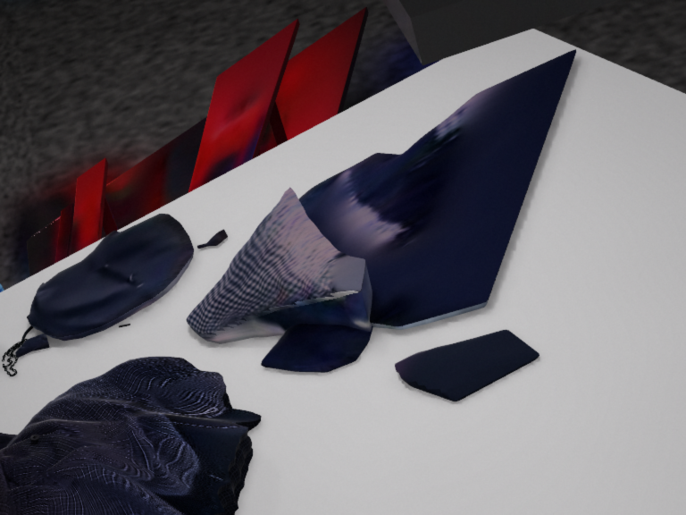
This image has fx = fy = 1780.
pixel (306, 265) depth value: 390 centimetres
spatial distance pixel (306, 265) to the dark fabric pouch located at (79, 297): 62 centimetres
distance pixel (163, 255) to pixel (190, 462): 89 centimetres
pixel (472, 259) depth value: 394 centimetres
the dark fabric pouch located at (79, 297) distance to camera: 420 centimetres
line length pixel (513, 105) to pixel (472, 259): 64 centimetres
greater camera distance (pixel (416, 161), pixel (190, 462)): pixel (416, 161)
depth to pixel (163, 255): 425 centimetres
